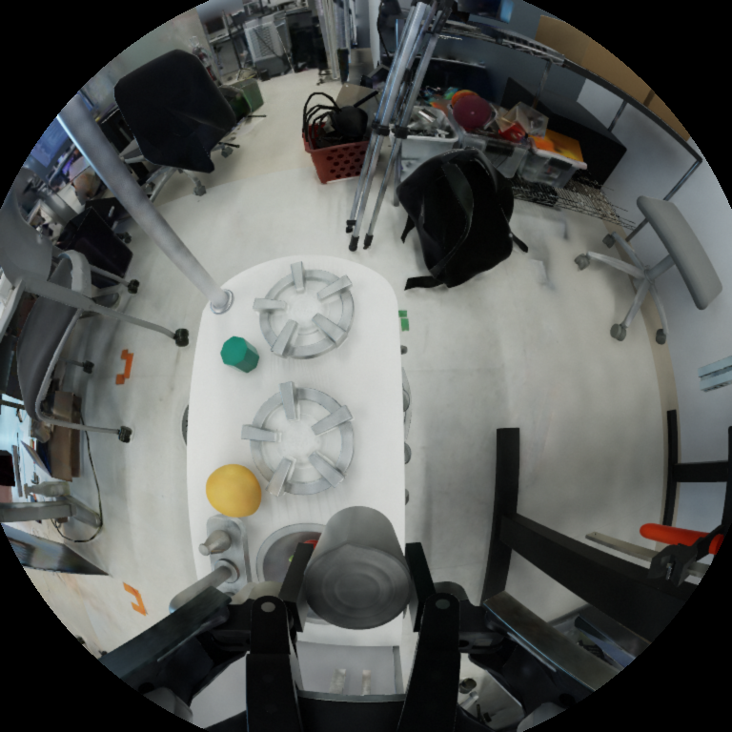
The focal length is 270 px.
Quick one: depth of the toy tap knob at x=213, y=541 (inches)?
9.5 in.
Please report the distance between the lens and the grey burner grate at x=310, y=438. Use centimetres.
31.3 cm.
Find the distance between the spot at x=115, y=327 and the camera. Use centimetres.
89.8 cm.
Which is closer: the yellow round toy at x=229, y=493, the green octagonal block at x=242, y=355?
The yellow round toy.
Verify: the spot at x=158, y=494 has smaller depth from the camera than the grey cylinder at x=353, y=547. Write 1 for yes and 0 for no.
0
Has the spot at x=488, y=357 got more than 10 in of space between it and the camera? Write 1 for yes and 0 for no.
1
